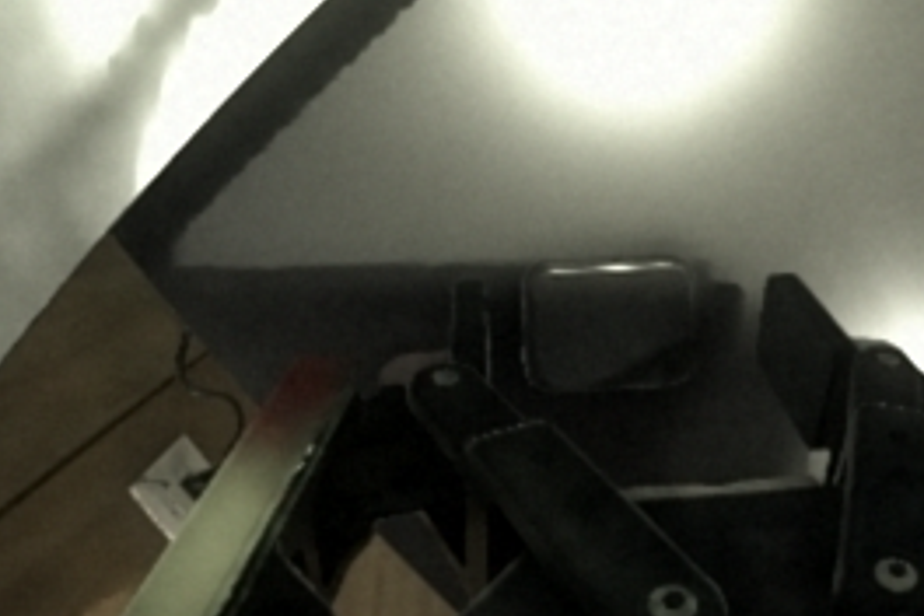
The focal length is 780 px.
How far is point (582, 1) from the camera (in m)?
0.175
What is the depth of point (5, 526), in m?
0.502
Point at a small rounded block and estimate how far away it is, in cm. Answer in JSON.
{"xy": [579, 334], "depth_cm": 17.9}
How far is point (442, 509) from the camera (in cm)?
12.4
